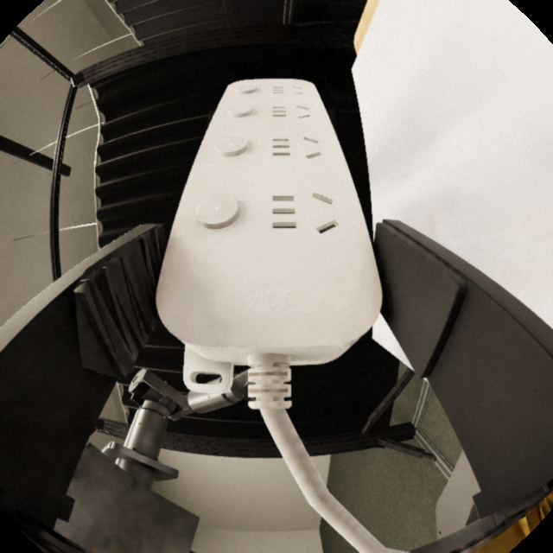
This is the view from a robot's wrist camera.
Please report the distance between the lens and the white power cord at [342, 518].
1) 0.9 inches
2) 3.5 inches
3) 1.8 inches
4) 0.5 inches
3)
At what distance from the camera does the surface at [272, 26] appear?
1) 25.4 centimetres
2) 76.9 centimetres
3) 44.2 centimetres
2)
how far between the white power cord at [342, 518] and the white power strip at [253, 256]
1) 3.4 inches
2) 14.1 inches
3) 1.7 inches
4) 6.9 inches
1)
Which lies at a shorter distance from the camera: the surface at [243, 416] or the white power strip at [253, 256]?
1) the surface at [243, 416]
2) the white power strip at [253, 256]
2)
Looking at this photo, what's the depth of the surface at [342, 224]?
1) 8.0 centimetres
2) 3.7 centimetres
1)
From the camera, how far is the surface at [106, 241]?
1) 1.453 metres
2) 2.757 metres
1)
